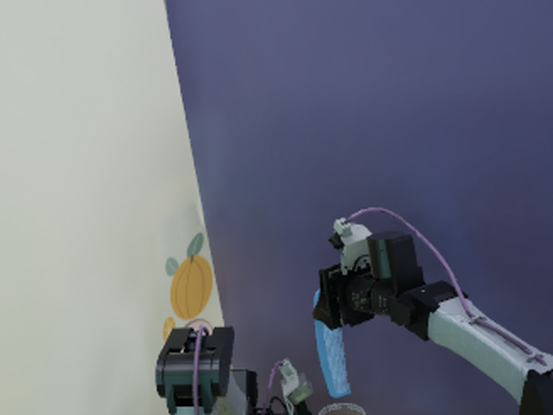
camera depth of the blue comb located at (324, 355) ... 136.8 centimetres
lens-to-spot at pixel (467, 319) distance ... 107.1 centimetres
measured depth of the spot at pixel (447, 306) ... 109.9 centimetres
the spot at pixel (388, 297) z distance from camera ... 116.1 centimetres
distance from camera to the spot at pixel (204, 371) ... 109.3 centimetres
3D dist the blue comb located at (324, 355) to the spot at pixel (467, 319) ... 35.8 centimetres
